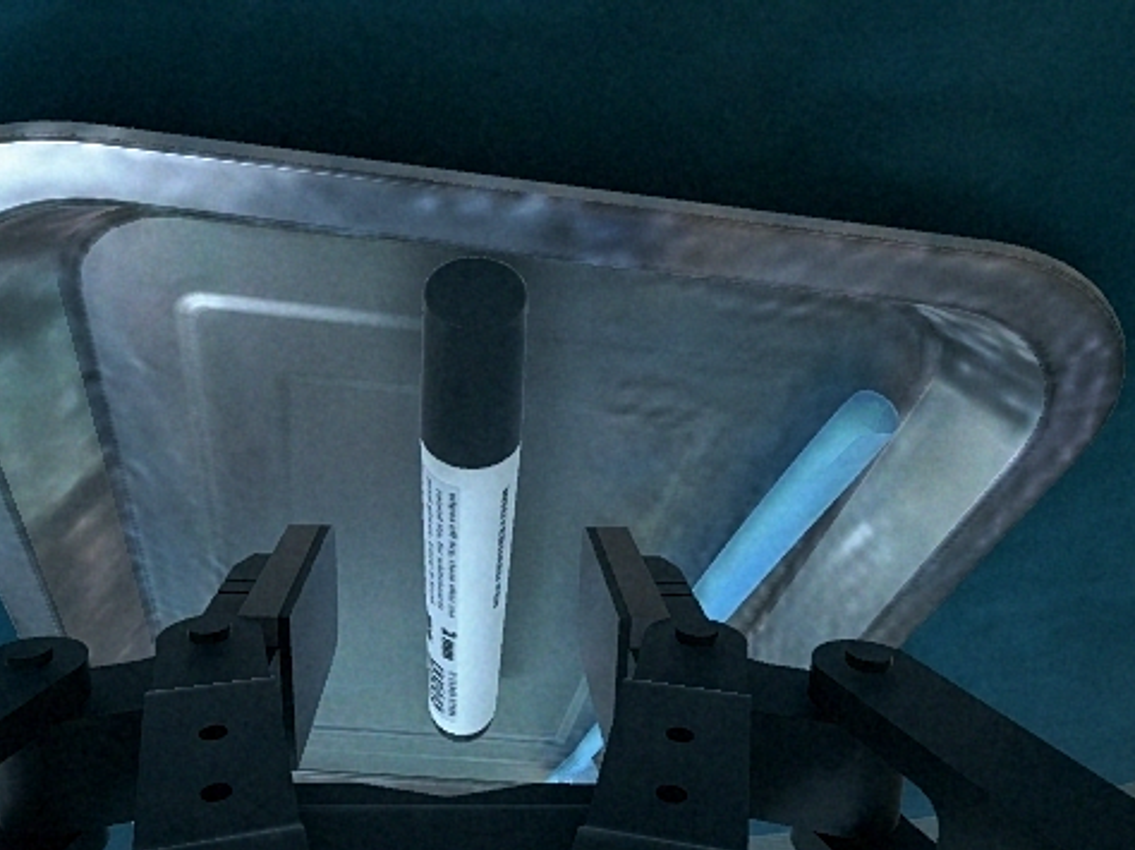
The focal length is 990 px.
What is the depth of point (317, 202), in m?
0.124
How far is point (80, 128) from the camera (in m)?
0.118
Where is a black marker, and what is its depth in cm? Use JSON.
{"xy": [475, 513], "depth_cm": 17.4}
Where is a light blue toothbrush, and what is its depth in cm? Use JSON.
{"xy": [808, 484], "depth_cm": 18.0}
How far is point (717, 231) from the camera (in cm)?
12.7
